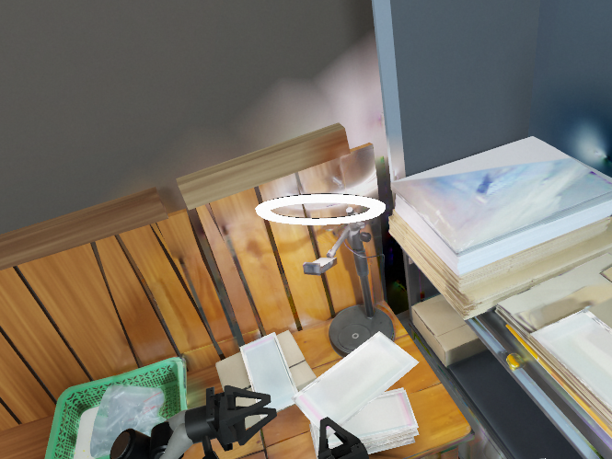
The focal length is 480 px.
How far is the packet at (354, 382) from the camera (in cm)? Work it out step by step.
True span ≈ 20.2 cm
Endpoints: (308, 418), (401, 348)
Span in the image = √((401 - 308)² + (418 - 348)²) = 116 px
Distance = focal length × true span / span in the image = 480 × 20.2 / 116 = 83.6 cm
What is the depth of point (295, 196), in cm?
81.1
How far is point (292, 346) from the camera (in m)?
1.169
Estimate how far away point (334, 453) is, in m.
0.703
